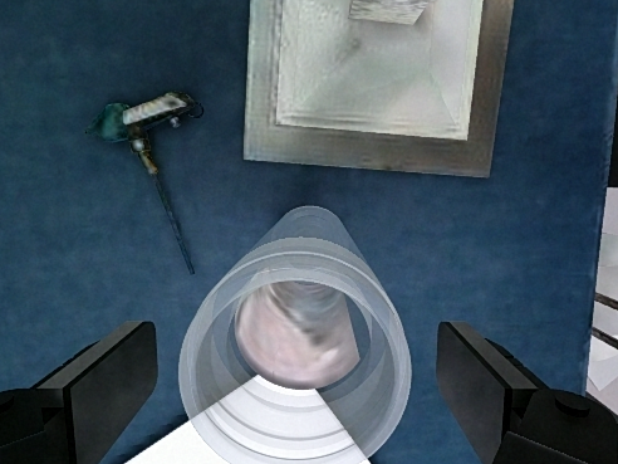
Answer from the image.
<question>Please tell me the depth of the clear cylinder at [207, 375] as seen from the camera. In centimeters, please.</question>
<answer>10.5 cm</answer>
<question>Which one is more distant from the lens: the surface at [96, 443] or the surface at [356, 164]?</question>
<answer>The surface at [356, 164]</answer>
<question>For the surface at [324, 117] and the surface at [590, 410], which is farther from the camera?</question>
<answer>The surface at [324, 117]</answer>
